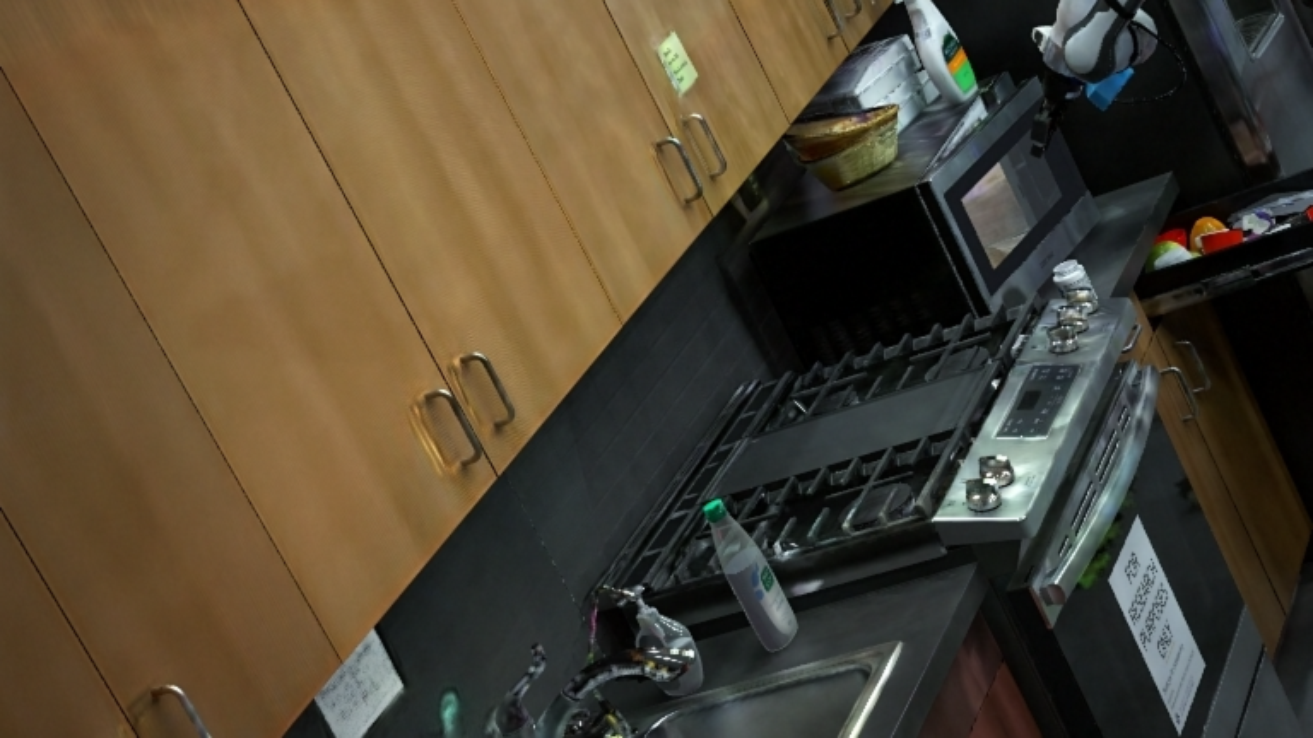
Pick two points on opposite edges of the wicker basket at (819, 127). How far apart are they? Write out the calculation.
Actual span: about 19.5 cm
Opposite edges: (784, 141), (897, 124)
Apparent span = sqrt((897 - 784)^2 + (141 - 124)^2) = 114 px
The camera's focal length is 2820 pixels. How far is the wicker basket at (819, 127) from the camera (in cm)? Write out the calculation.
Distance from the camera = focal length * actual span / apparent span = 2820 * 19.5 / 114 = 482.4 cm
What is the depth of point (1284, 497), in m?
5.29
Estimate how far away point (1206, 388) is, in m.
5.01
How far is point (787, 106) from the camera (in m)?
4.62
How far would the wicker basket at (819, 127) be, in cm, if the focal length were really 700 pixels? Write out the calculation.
Distance from the camera = focal length * actual span / apparent span = 700 * 19.5 / 114 = 119.7 cm
